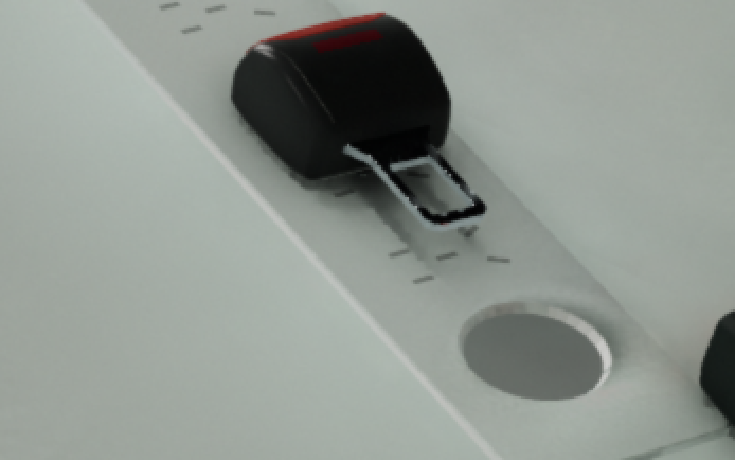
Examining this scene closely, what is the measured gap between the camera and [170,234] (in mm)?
1619

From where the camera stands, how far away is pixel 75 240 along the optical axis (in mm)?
1610

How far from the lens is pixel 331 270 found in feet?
5.287

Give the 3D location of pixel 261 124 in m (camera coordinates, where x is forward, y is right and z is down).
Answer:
(1.648, -0.030, -0.030)

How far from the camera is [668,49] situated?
5.659ft

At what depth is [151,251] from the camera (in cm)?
161.1

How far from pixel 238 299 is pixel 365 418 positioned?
58 millimetres

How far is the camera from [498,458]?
1.557m

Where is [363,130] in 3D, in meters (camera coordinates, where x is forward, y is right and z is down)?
(1.632, -0.001, -0.028)

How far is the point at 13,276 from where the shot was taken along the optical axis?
159.4cm

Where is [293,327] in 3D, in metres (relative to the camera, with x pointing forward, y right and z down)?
(1.594, -0.020, 0.027)

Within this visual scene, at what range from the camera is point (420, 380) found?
158.2 centimetres

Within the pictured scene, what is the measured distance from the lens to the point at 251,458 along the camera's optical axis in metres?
1.546
